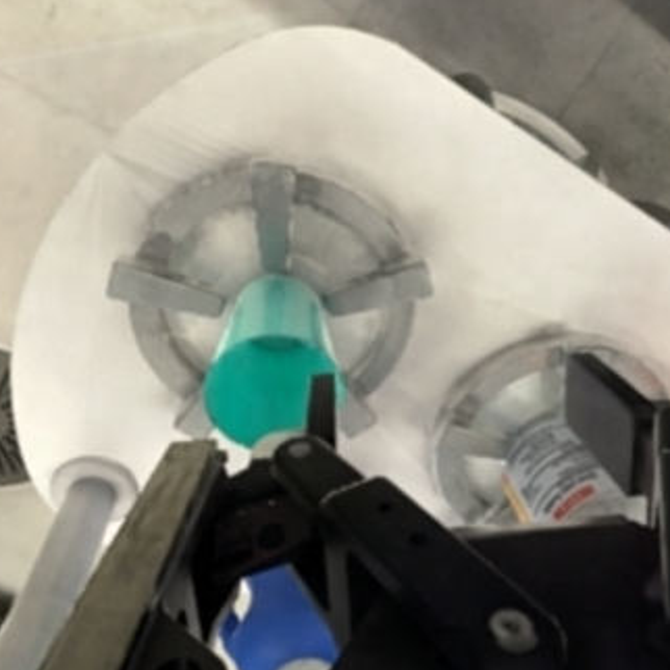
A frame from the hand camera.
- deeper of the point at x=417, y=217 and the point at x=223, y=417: the point at x=417, y=217
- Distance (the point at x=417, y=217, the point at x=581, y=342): 9.9 cm
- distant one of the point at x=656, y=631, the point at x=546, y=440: the point at x=546, y=440
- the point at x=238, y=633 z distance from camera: 25.3 cm
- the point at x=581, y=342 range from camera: 27.6 cm
